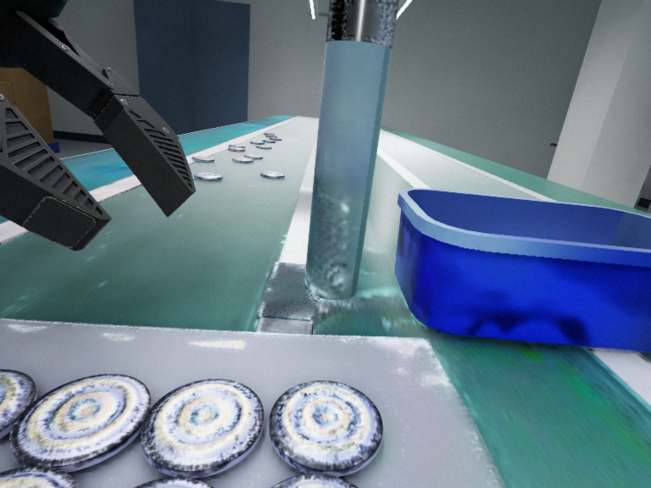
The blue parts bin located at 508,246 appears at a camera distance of 9 in.
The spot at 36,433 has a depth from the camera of 5 in.
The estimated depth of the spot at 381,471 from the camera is 6 in.
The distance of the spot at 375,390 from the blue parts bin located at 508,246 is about 4 in.
